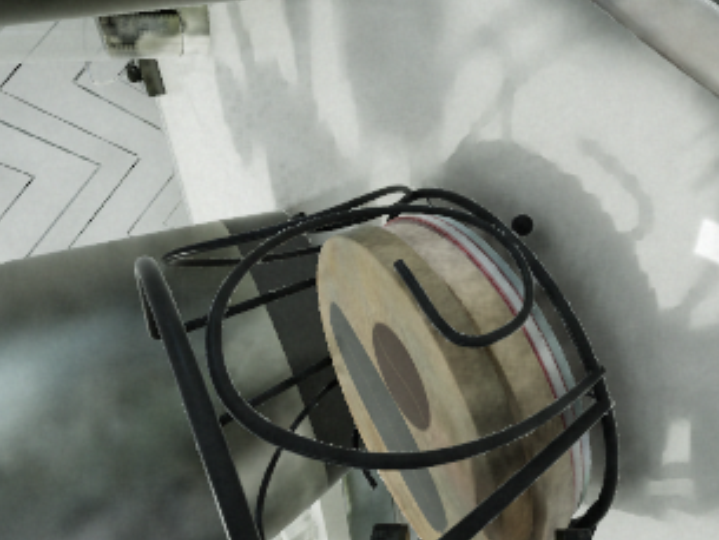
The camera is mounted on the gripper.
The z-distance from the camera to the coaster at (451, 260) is 113 millimetres.
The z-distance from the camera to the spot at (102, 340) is 273 millimetres.
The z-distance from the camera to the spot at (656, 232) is 80 millimetres.
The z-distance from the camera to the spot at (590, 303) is 106 millimetres.
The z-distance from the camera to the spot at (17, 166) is 943 millimetres.
